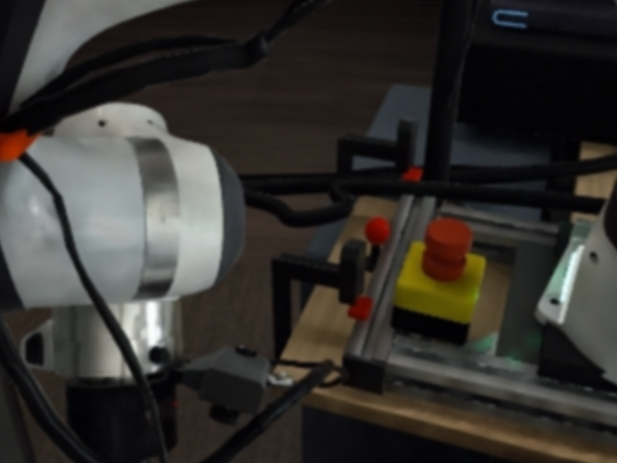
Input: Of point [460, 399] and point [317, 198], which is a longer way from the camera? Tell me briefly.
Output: Point [317, 198] is farther.
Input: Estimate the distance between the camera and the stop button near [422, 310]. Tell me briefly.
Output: It's 71.4 centimetres away.
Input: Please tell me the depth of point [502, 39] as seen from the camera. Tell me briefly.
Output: Approximately 103.9 centimetres.
